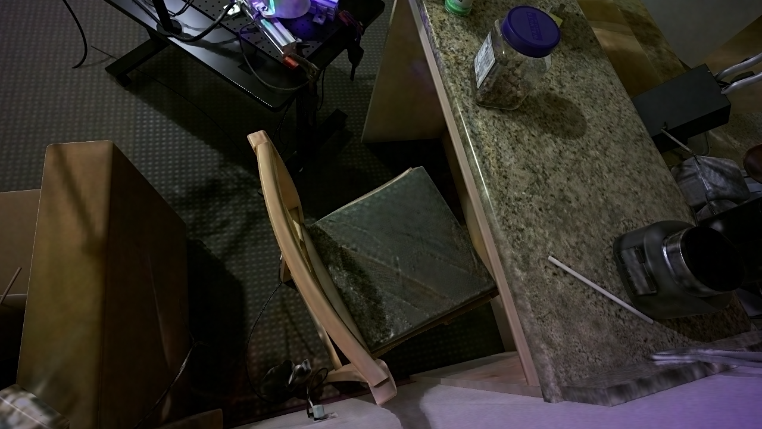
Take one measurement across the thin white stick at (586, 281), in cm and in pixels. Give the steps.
True span ≈ 23.1 cm
Edge pixels: (548, 257), (652, 322)
Apparent span = √((652 - 548)² + (322 - 257)²) = 123 px
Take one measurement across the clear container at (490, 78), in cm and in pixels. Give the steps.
True span ≈ 14.4 cm
Edge pixels: (478, 51), (531, 90)
Apparent span = √((531 - 478)² + (90 - 51)²) = 66 px
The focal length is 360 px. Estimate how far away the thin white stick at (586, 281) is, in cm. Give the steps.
Distance from the camera = focal length · true span / apparent span = 360 · 23.1 / 123 = 67.6 cm
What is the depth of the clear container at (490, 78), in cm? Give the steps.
Distance from the camera = focal length · true span / apparent span = 360 · 14.4 / 66 = 78.5 cm
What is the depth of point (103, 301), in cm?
77.0
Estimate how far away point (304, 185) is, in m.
1.72
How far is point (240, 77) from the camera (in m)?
1.00
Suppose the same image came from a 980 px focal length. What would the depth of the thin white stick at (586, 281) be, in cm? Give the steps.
Distance from the camera = focal length · true span / apparent span = 980 · 23.1 / 123 = 184.0 cm
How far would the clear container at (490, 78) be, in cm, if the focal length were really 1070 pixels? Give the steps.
Distance from the camera = focal length · true span / apparent span = 1070 · 14.4 / 66 = 233.5 cm
